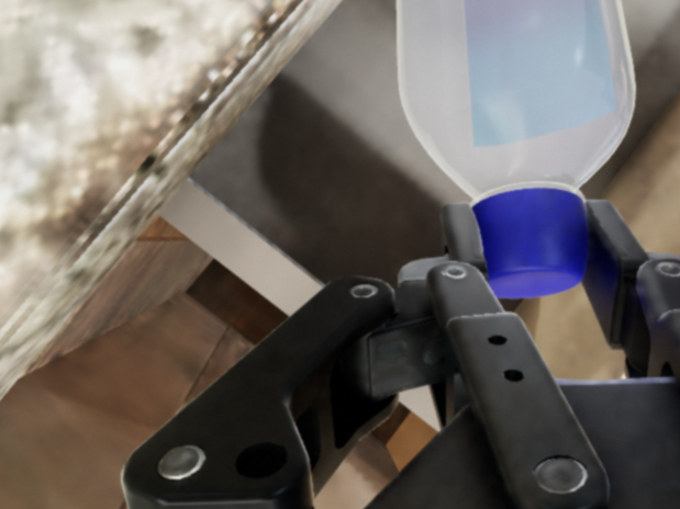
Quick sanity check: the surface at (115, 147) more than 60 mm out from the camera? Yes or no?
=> Yes
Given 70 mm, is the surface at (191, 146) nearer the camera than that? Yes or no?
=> No
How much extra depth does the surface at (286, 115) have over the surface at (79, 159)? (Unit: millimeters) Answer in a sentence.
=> The distance from the camera to the surface at (286, 115) exceeds that to the surface at (79, 159) by 132 mm.
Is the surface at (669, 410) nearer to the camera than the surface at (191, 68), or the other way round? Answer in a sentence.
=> Comparing the surface at (191, 68) with the surface at (669, 410), the nearer to the camera is the surface at (669, 410).
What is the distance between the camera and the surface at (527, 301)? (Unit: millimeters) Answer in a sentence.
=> The estimated depth of the surface at (527, 301) from the camera is 250 mm.
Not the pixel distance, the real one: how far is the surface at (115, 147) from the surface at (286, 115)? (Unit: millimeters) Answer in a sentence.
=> The straight-line distance between the surface at (115, 147) and the surface at (286, 115) is 137 mm.
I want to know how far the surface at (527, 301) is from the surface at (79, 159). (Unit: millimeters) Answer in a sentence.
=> As the crow flies, the surface at (527, 301) to the surface at (79, 159) is 188 mm.
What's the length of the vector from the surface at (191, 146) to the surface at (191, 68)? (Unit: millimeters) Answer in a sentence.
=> The surface at (191, 146) and the surface at (191, 68) sit about 16 mm from each other.
